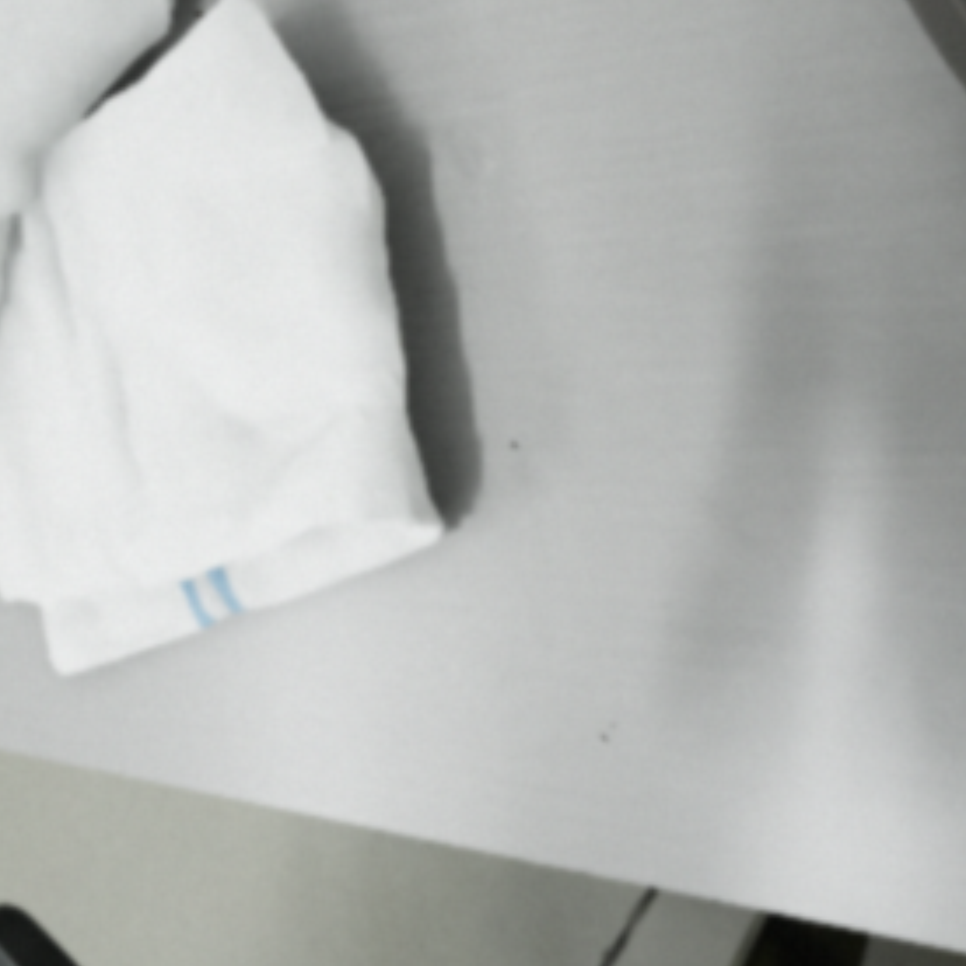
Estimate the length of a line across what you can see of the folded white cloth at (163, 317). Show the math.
True span ≈ 15.0 cm
Edges: (93, 115), (264, 604)
Span in pixels = √((264 - 93)² + (604 - 115)²) = 518 px
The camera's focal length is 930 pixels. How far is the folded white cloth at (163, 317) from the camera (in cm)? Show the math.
Depth = focal length · true span / span in pixels = 930 · 15.0 / 518 = 26.9 cm
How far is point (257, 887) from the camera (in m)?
1.588
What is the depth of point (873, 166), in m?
0.214
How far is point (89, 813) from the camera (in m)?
1.741
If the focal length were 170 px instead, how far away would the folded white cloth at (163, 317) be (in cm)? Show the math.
Depth = focal length · true span / span in pixels = 170 · 15.0 / 518 = 4.9 cm
